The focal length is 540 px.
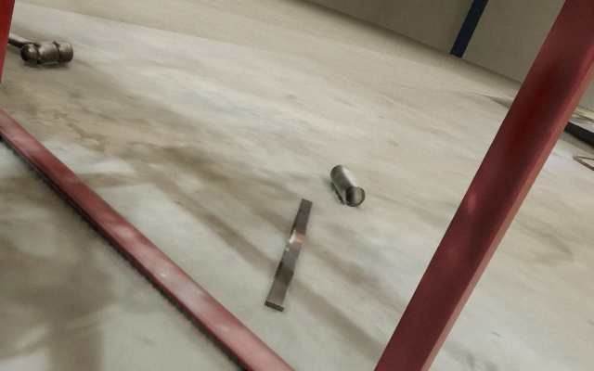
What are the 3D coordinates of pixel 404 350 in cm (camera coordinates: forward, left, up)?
(30.2, -6.0, -9.2)

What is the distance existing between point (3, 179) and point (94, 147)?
0.145 metres

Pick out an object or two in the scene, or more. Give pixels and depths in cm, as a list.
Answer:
- hammer [45, 53]: 84.0 cm
- dark flat steel bar [288, 271]: 52.3 cm
- short steel tube [346, 185]: 76.2 cm

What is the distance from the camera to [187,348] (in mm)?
383

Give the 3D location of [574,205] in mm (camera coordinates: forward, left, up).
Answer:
(1332, -682, -49)

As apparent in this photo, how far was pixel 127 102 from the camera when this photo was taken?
836 millimetres

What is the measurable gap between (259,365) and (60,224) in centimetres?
21.9

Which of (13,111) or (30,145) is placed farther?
(13,111)

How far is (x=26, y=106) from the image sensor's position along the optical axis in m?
0.681

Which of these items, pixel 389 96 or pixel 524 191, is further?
pixel 389 96

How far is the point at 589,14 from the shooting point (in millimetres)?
236

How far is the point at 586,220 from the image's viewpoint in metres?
1.226

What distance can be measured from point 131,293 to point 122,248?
0.052 meters

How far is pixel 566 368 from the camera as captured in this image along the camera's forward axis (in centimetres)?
55.3

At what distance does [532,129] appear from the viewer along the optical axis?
25.4 cm

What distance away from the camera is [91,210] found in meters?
0.487

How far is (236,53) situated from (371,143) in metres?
0.647

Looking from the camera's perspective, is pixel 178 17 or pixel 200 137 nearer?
pixel 200 137
